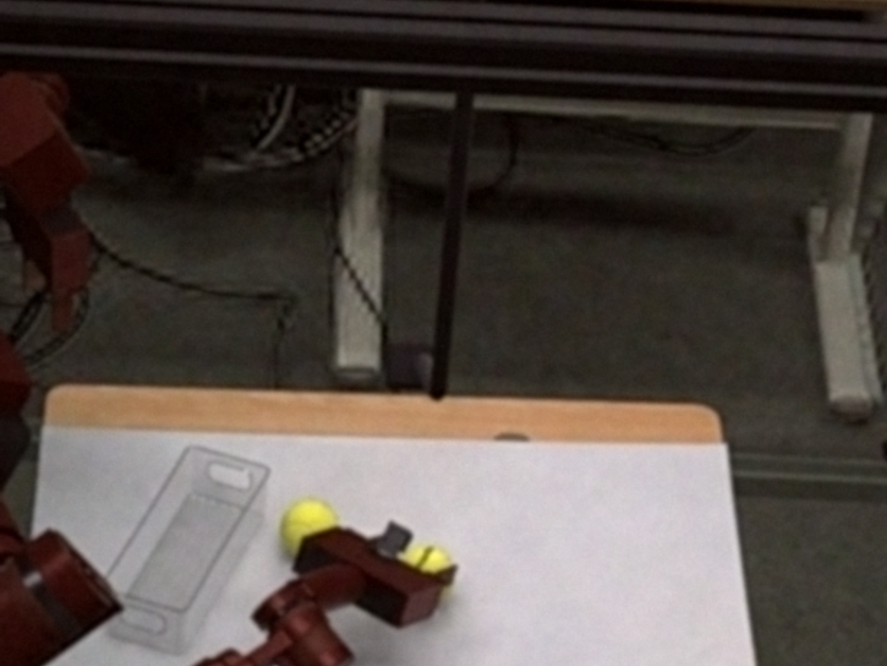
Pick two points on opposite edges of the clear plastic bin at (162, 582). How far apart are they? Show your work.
Actual span ≈ 11.6 cm
Edges: (140, 523), (229, 575)
Span in pixels = √((229 − 140)² + (575 − 523)²) = 103 px
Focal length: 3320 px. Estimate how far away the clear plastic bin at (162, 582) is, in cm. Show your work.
Distance = focal length × actual span ÷ span in pixels = 3320 × 11.6 ÷ 103 = 373.9 cm
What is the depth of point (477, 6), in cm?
190.8
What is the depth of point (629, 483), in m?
3.836
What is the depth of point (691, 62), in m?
1.900
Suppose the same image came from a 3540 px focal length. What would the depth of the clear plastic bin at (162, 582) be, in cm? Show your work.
Distance = focal length × actual span ÷ span in pixels = 3540 × 11.6 ÷ 103 = 398.7 cm
